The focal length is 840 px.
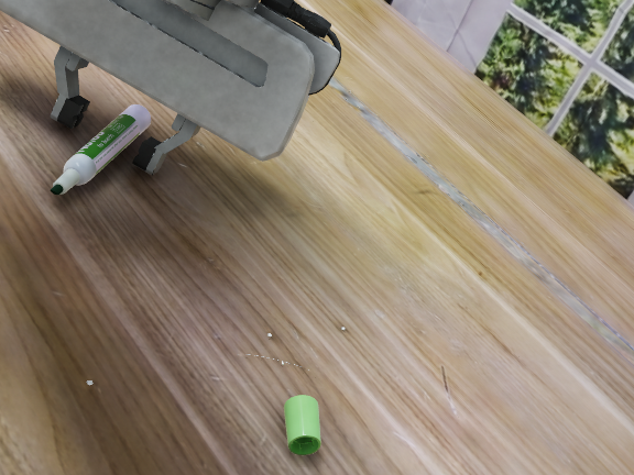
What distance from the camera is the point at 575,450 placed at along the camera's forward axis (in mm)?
504

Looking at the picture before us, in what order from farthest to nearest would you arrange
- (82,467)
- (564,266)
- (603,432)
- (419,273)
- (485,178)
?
(485,178) > (564,266) > (419,273) > (603,432) > (82,467)

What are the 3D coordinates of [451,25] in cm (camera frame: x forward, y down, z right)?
(100.2, -25.4, 16.1)

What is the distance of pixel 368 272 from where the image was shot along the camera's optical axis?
557 mm

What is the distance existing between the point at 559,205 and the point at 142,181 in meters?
0.430

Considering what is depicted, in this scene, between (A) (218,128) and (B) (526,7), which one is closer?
(A) (218,128)

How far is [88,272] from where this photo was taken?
441 millimetres

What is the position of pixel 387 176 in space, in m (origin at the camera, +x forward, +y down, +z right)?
(0.680, -0.050, 0.058)

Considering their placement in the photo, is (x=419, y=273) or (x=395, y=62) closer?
(x=419, y=273)

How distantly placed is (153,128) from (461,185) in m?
0.283

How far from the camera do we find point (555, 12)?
35.80 inches

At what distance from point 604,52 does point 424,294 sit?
452mm

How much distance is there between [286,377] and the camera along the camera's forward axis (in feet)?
1.456

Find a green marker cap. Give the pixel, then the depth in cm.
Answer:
(304,413), 40.5 cm

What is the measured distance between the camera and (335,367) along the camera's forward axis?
0.467 m

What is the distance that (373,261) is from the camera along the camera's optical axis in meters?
0.571

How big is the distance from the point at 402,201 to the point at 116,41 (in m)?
0.261

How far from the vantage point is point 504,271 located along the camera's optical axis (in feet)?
2.104
